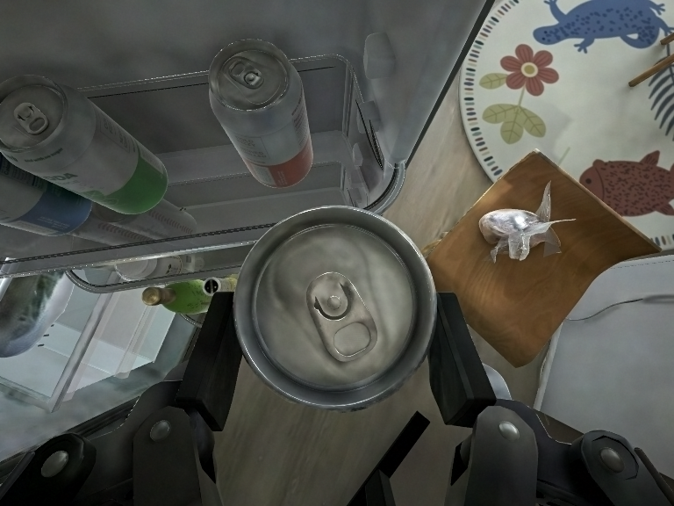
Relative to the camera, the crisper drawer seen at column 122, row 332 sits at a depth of 92.5 centimetres.
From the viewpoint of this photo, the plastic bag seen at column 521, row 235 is 57.5 centimetres away.
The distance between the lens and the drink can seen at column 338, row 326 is 8.6 centimetres.
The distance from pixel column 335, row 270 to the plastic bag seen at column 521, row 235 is 59.0 centimetres.
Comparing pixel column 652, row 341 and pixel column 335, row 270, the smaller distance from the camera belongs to pixel column 335, row 270.
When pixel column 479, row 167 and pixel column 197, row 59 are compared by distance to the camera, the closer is pixel column 197, row 59.
